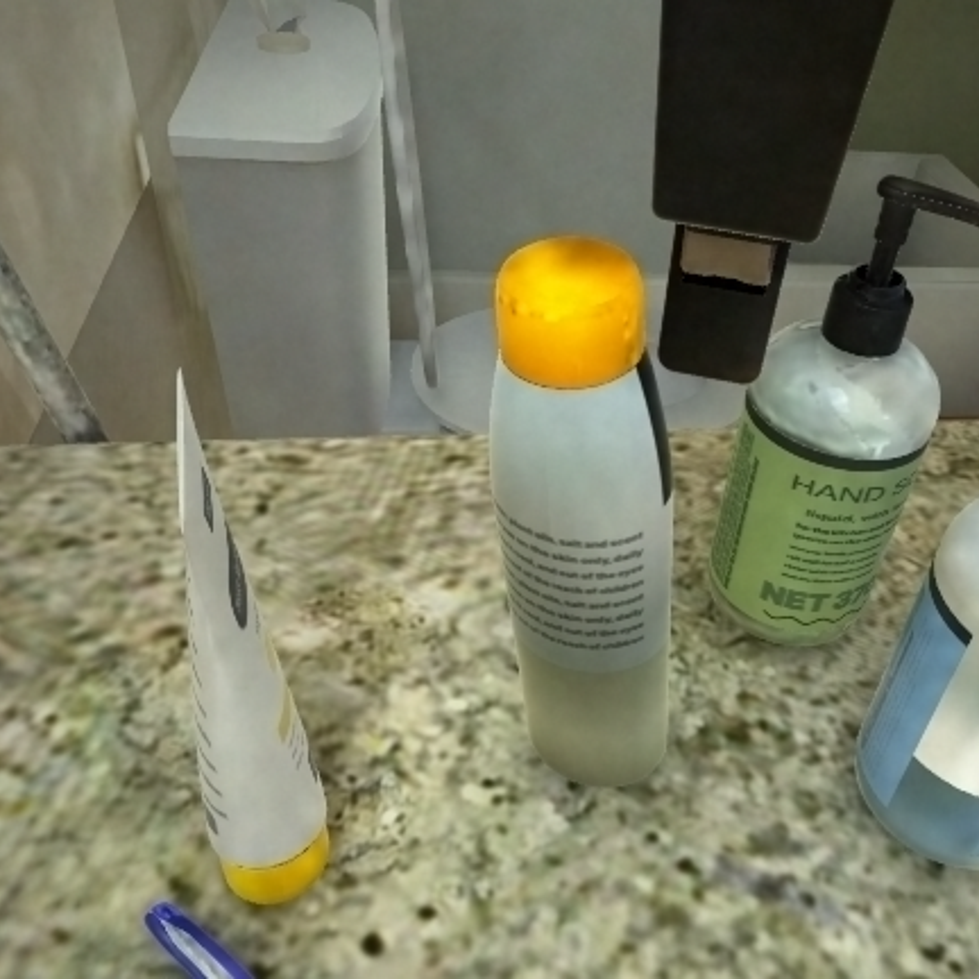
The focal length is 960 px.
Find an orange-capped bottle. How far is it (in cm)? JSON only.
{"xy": [594, 613], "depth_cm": 26.3}
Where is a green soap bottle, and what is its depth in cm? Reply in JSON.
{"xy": [819, 540], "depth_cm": 34.7}
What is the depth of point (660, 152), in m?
0.14
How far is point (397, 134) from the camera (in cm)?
101.8
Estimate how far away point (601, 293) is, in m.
0.20
